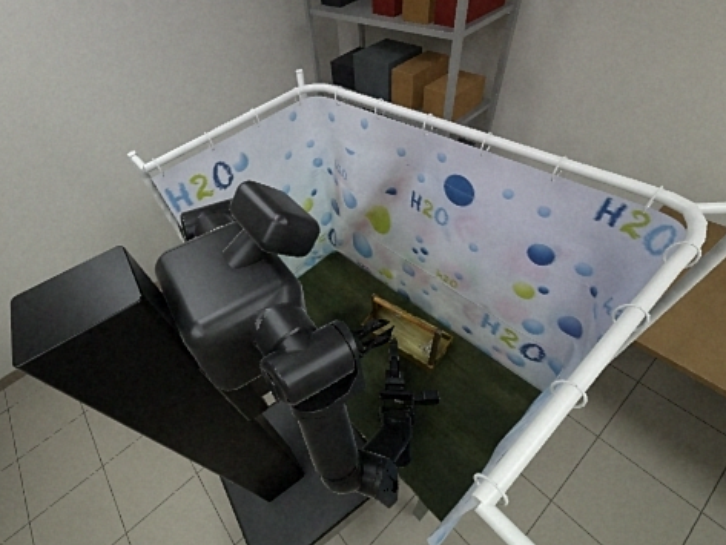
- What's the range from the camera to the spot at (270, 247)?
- Approx. 0.54 m
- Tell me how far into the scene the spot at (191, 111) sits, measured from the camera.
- Approx. 2.07 m
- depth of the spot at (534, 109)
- Approx. 1.98 m
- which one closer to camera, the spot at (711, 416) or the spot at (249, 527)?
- The spot at (249, 527)
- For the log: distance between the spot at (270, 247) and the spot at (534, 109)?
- Approx. 1.91 m
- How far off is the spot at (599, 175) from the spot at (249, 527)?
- Approx. 1.57 m
